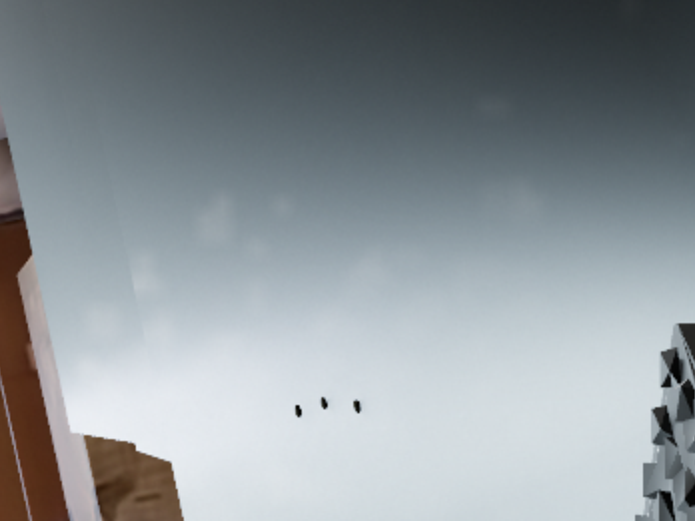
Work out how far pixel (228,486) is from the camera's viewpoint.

Relative to the camera, pixel (228,486) sits at a depth of 25.4 inches.

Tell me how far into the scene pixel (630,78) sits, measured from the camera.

The distance from the camera to pixel (630,78) is 10.4 inches.

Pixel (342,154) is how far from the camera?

The range from the camera to pixel (342,154) is 16.4 inches.

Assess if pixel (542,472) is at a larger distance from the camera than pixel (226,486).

No

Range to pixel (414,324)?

Looking through the camera, pixel (414,324) is about 15.3 inches away.

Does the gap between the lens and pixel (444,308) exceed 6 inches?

Yes

